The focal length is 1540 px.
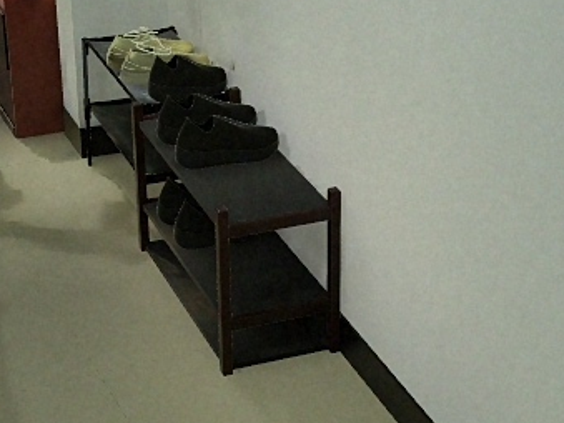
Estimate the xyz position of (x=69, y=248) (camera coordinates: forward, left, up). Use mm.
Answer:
(4008, 556, -98)

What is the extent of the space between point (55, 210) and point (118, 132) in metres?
0.276

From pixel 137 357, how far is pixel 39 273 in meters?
0.495

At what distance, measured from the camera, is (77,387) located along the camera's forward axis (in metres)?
3.409

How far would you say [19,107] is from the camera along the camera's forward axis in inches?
181.97

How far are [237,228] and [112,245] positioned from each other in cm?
80.5

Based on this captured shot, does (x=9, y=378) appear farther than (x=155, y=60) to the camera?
No

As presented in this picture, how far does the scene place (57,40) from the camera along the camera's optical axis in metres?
4.582

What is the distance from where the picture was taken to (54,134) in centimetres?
469.6

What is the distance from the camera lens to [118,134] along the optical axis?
13.814 ft

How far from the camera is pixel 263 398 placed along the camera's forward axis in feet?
11.023

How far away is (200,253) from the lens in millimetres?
3684

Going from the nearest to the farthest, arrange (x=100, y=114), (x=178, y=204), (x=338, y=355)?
(x=338, y=355) → (x=178, y=204) → (x=100, y=114)

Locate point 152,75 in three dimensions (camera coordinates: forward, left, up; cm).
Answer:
(390.2, 33.0, 34.5)

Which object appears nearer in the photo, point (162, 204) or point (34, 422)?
point (34, 422)

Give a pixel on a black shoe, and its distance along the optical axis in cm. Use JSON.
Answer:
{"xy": [208, 152], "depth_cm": 356.1}

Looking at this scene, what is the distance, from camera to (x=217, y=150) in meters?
3.569

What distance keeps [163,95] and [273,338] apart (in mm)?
739
